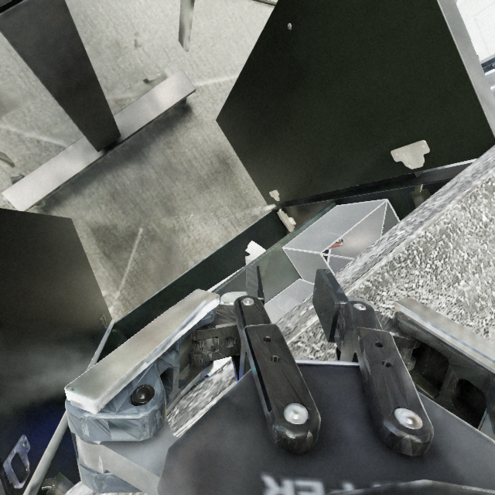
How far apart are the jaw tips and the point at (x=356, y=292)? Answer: Roughly 3.6 inches
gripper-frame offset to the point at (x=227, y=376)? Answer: Left 1.4 inches, down 3.6 inches, forward 1.1 inches
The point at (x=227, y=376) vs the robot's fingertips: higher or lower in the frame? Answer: Lower
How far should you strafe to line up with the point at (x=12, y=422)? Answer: Left 10.4 inches
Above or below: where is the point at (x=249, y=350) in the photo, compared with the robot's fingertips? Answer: Below
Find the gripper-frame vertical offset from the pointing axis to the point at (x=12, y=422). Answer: Down 8.1 inches
